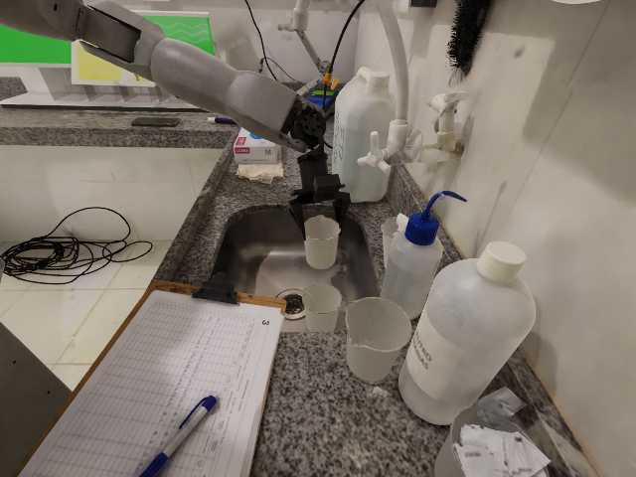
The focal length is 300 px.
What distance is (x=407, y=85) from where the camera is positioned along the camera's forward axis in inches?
16.32

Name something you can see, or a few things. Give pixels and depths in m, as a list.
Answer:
- white tap spout (398, 51): 0.392 m
- white detergent bottle (478, 329): 0.246 m
- plastic beaker (381, 344): 0.442 m

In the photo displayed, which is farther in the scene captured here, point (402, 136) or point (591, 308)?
point (402, 136)

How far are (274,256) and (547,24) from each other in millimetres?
682

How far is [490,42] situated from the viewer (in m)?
0.397

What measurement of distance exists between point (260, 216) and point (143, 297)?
0.366m

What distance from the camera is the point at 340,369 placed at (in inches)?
16.36

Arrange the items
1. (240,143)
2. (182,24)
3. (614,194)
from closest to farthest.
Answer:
(614,194) → (240,143) → (182,24)

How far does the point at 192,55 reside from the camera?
557 mm

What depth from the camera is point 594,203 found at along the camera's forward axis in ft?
0.832

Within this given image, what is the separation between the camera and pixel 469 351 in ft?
0.861

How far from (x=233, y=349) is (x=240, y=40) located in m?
1.422

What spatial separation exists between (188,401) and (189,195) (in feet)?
5.453

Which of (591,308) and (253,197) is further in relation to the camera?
(253,197)

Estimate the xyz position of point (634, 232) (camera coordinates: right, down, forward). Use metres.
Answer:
(0.236, -0.005, 0.223)

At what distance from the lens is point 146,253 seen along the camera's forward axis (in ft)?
6.271

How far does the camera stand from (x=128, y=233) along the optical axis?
197.1 centimetres

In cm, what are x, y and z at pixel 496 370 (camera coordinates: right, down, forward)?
(16.7, 12.4, 28.0)
